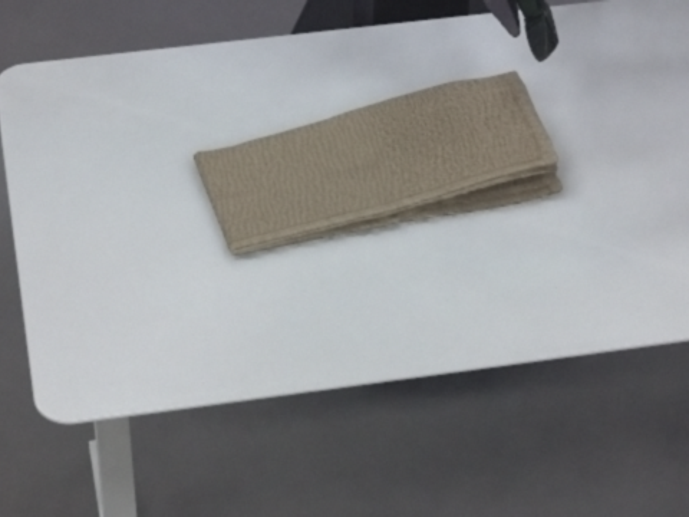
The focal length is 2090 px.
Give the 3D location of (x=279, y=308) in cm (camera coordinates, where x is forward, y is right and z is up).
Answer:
(226.3, -7.1, -5.3)

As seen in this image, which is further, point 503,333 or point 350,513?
point 350,513

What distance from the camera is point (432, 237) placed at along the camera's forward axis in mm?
2346

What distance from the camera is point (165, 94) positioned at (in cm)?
251.9

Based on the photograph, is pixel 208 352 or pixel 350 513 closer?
pixel 208 352

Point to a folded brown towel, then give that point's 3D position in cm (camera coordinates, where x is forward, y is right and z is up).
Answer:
(251, 203), at (236.0, -10.4, 6.2)

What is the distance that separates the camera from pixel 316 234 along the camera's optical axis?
233.6 centimetres

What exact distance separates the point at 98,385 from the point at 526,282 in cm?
48.2

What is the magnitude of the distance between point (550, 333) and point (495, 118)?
30.7 cm

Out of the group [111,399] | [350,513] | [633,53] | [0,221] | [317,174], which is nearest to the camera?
[111,399]

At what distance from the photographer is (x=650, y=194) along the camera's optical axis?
7.886 ft

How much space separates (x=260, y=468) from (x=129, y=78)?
0.796m

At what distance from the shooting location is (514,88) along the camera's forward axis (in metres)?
2.445

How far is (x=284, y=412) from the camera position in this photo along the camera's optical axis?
3.196 meters

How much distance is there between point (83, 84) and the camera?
2.530m

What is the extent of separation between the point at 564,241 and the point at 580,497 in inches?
33.01

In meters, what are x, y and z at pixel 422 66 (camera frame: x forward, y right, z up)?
(2.565, 0.096, 0.235)

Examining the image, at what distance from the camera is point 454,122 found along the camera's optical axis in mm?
2423
